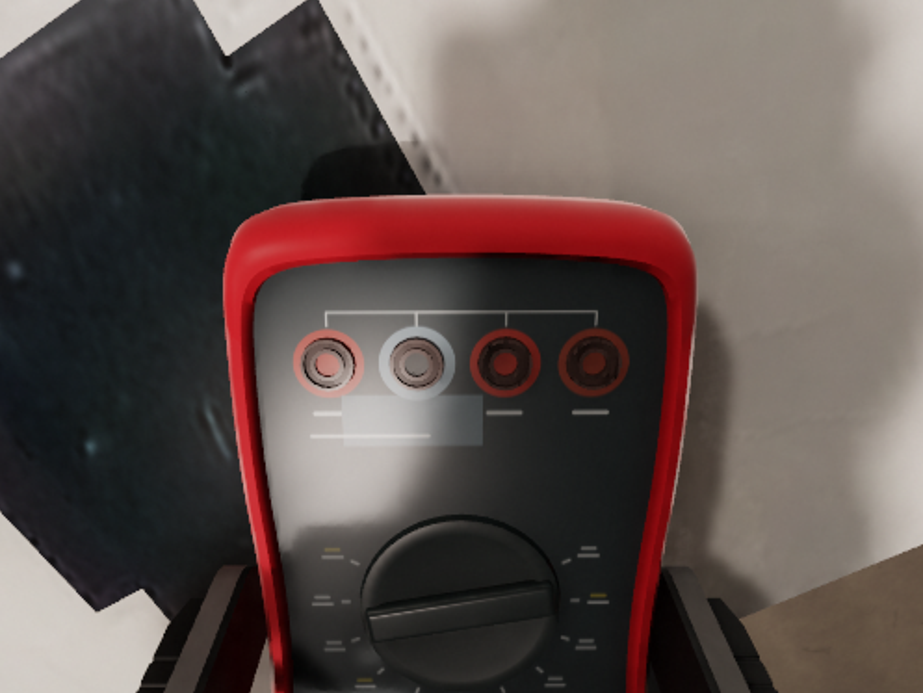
What vertical correction in the tool frame aligns the tool tip with pixel (114, 194)?
Answer: Up by 7.3 cm
Give the along-axis distance from the fingertip plane to pixel (114, 194).
Answer: About 4.9 cm
To get my fingers lined up with pixel (114, 194), which way and how far do I move sideways?
Answer: Left by 8.3 cm
